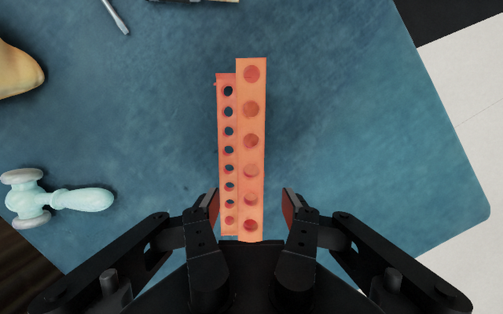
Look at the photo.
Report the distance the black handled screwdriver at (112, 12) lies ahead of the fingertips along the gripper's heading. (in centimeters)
Something like 9.5 cm.
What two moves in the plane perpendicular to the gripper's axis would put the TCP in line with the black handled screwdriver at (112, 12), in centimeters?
The alignment correction needed for the black handled screwdriver at (112, 12) in the gripper frame is 15.6 cm left and 18.5 cm up.
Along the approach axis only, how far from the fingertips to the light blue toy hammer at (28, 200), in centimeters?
Approx. 7.6 cm.
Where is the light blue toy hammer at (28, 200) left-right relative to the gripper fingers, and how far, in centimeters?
I'd say 28.3 cm left.
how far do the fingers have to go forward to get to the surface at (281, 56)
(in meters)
Roughly 0.103 m ahead of the tips.
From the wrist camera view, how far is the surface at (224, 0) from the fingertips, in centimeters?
The gap is 21.9 cm.
